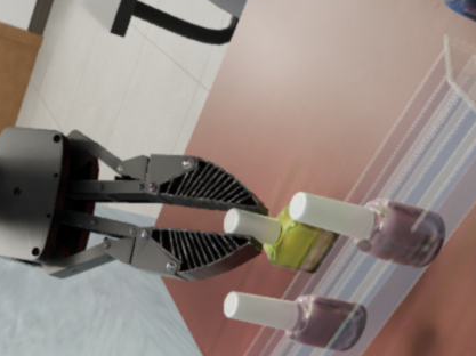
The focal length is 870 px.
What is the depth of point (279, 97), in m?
0.777
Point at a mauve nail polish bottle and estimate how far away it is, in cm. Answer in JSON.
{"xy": [385, 240], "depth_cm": 45.7}
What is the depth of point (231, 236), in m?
0.498
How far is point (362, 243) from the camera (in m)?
0.467
